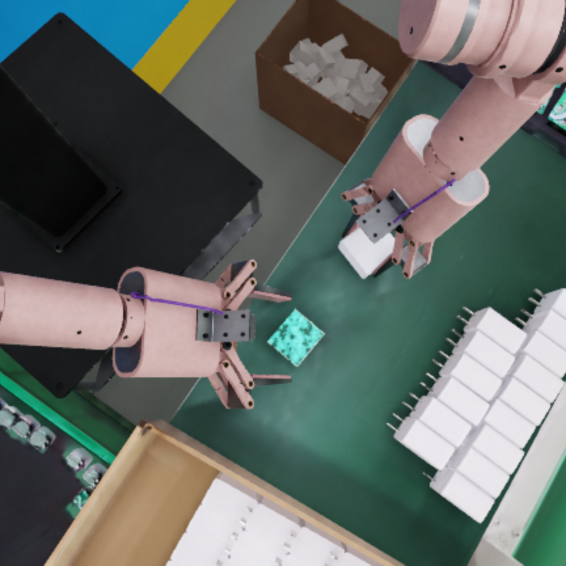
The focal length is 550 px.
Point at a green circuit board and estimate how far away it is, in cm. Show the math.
Location: (295, 342)
Opposite edges: (281, 355), (310, 321)
Size in the image = √((310 − 281)² + (355 − 321)²) = 45 px
True size ≈ 4.8 cm
Depth = focal length × true size ÷ size in the image = 550 × 4.8 ÷ 45 = 58.7 cm
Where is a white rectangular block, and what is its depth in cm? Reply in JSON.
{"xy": [545, 391], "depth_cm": 59.1}
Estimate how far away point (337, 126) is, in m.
1.308
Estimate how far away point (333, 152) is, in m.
1.451
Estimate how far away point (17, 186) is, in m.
0.842
